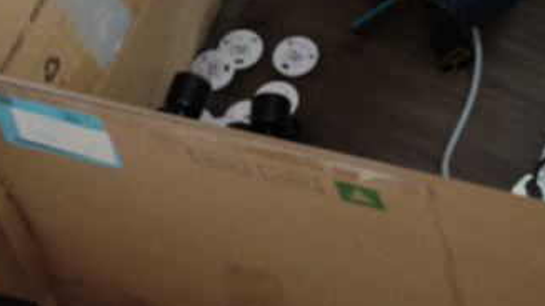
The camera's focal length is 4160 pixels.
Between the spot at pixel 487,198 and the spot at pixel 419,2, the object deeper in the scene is the spot at pixel 419,2.
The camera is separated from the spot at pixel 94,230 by 3.27 m.
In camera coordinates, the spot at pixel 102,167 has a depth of 3.16 m.
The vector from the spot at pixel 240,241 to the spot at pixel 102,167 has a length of 0.12 m.
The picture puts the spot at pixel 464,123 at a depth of 3.42 m.
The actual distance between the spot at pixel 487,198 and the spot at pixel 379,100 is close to 0.55 m.
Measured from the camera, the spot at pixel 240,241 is 3.19 m away.
